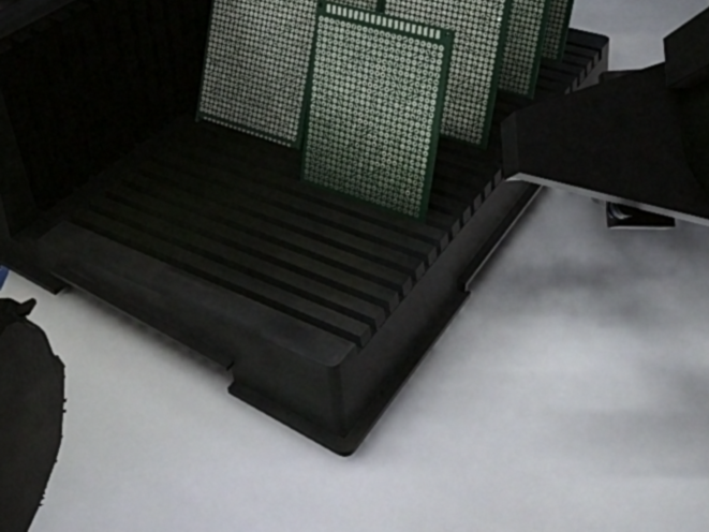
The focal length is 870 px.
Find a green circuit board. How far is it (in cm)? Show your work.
Location: (380, 159)
Opposite edges: (357, 201), (386, 14)
Span in the image = √((386 - 357)² + (201 - 14)²) = 189 px
True span ≈ 7.6 cm
Depth = focal length · true span / span in the image = 870 · 7.6 / 189 = 35.0 cm
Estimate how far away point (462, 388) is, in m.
0.326
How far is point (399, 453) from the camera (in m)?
0.305
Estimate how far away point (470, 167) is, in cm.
36.7
